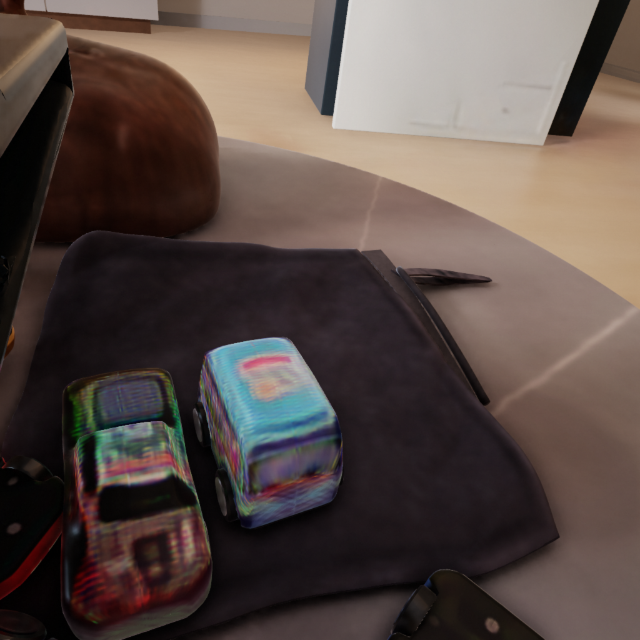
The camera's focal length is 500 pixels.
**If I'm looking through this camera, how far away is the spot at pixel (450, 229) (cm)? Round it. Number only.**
30

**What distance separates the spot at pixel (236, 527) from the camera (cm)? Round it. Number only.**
12

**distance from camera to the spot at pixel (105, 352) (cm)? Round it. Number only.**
17

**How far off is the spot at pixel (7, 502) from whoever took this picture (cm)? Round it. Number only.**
11

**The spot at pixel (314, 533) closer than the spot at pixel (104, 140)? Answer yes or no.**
yes

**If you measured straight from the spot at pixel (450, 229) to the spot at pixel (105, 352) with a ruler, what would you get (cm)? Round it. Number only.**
21

